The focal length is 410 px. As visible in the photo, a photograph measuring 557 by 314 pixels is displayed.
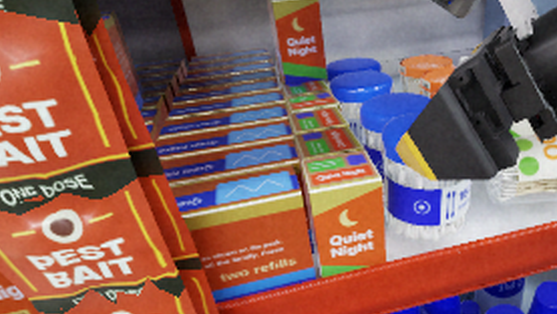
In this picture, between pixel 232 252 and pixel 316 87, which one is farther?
pixel 316 87

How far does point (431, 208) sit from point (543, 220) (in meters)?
0.117

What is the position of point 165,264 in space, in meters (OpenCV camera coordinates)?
(-0.055, 0.055, 0.218)

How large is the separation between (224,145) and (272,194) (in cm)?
9.4

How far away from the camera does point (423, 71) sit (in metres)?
0.477

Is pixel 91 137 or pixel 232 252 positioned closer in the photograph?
pixel 91 137

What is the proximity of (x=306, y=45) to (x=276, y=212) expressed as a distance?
0.249 meters

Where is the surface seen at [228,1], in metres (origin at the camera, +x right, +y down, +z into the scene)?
(-0.068, -0.234, 0.677)

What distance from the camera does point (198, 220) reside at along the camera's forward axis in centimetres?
25.2

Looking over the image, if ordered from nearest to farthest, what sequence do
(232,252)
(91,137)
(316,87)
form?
(91,137), (232,252), (316,87)

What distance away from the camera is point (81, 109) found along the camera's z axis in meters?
0.186

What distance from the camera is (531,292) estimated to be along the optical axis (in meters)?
0.619

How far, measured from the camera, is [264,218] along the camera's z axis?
0.839 feet

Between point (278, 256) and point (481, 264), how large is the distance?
0.159 metres

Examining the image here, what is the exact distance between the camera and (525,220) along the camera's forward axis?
0.313 metres

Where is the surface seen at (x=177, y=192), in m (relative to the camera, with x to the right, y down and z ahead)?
(-0.061, 0.024, 0.278)

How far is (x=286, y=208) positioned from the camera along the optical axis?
254 millimetres

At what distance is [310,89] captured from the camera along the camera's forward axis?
0.439m

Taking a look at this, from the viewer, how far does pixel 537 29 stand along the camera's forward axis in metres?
0.210

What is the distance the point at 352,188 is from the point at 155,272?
119 mm

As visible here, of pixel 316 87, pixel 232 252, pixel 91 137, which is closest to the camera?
pixel 91 137
